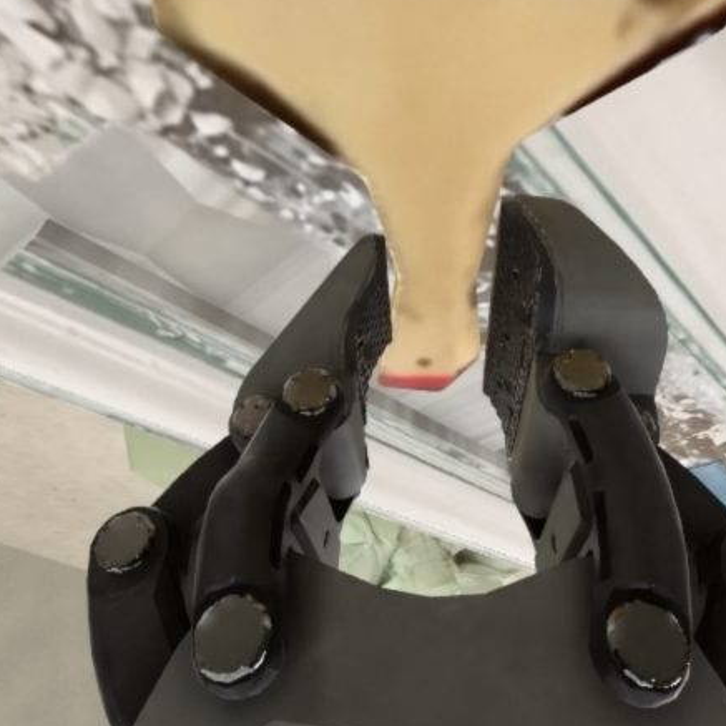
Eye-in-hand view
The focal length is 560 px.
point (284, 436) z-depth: 8.0 centimeters.
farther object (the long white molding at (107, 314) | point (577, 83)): The long white molding at (107, 314).
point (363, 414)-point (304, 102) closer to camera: Point (304, 102).
